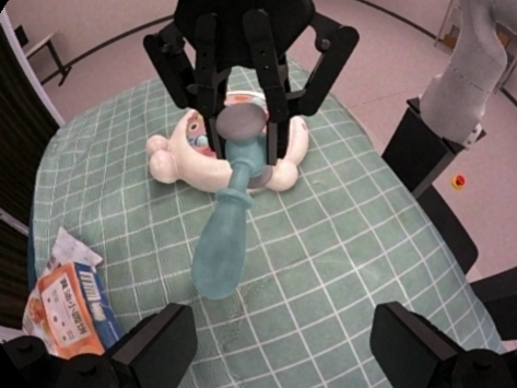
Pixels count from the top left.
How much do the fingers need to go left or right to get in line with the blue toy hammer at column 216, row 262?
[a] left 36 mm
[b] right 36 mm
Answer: [a] left 36 mm
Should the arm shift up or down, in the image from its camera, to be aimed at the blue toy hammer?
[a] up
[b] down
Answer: [a] up
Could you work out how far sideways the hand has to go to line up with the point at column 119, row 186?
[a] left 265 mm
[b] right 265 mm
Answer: [a] left 265 mm
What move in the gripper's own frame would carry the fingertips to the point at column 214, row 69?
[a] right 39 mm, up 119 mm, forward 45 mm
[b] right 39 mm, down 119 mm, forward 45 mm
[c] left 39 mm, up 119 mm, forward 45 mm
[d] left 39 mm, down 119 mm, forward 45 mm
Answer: [c] left 39 mm, up 119 mm, forward 45 mm
